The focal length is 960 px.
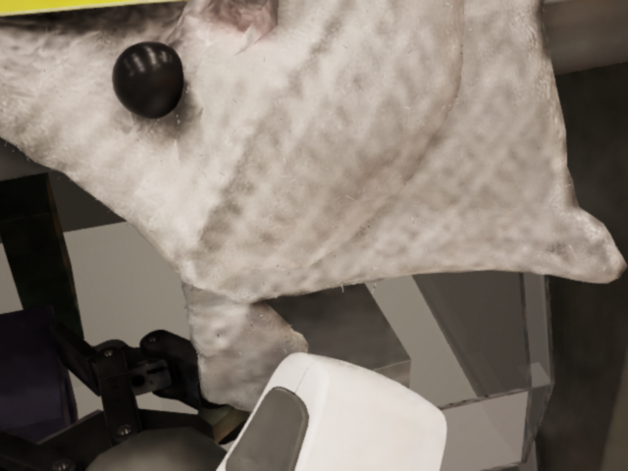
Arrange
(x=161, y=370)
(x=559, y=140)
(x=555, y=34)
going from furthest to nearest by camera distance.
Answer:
1. (x=161, y=370)
2. (x=555, y=34)
3. (x=559, y=140)

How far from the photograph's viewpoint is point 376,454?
27.2 cm

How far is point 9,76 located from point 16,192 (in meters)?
0.275

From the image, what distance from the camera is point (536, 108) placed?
240 millimetres

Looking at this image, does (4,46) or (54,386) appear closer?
(4,46)

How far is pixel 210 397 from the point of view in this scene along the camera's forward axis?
0.290 metres

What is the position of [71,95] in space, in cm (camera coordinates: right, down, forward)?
(-5.9, -3.4, 23.5)

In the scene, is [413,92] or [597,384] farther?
[597,384]

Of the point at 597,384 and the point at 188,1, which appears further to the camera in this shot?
the point at 597,384

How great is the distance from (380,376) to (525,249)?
0.058m

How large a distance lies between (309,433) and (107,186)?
0.084 metres

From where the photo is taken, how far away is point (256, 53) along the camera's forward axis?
22.0 centimetres

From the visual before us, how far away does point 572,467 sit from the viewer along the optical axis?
1.472ft

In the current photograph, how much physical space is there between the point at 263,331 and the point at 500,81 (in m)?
0.094

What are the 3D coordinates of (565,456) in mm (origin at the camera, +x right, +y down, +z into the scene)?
(120, 105, 453)

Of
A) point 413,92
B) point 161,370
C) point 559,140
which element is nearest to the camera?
point 413,92

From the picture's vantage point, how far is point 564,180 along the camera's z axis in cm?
25.2

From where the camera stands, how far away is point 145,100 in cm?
22.4

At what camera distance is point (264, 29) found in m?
0.219

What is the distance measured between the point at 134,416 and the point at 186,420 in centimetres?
1.9

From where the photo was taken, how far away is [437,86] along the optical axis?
0.229 metres

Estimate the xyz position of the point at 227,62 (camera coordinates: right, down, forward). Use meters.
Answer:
(-0.020, -0.040, 0.222)

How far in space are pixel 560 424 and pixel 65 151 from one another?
30.0 centimetres
